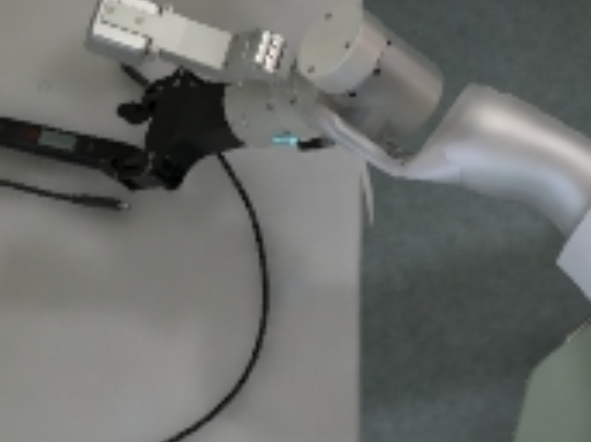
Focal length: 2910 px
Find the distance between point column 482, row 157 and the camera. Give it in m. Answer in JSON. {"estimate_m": 1.85}
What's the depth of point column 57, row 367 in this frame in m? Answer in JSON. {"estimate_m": 2.05}
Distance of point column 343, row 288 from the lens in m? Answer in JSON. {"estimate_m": 2.06}
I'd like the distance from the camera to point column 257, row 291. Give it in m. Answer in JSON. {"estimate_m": 2.06}
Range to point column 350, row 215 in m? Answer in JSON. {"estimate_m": 2.08}
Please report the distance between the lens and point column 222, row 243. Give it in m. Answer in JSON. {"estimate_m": 2.09}
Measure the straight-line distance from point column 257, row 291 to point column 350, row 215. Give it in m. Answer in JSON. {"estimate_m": 0.09}
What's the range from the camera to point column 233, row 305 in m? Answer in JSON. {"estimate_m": 2.06}
